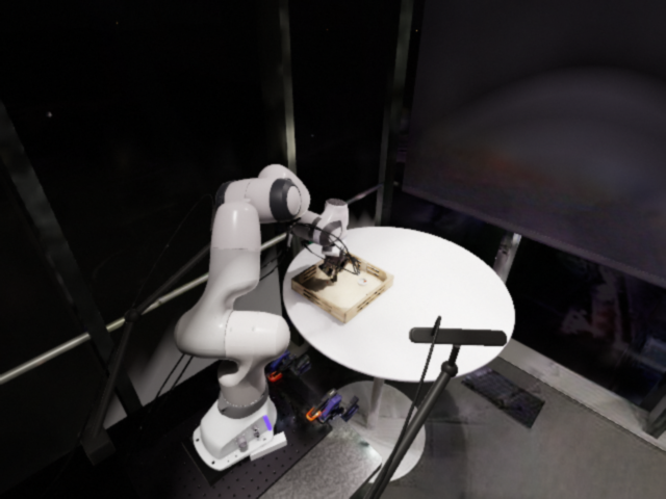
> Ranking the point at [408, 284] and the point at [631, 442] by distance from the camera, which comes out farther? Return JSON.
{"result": "point at [631, 442]"}
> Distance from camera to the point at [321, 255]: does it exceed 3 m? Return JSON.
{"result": false}
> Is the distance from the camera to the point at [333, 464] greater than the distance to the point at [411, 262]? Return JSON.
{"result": false}
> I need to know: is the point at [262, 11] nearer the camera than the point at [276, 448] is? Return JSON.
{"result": false}
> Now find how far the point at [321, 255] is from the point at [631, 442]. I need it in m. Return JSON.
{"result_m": 2.02}
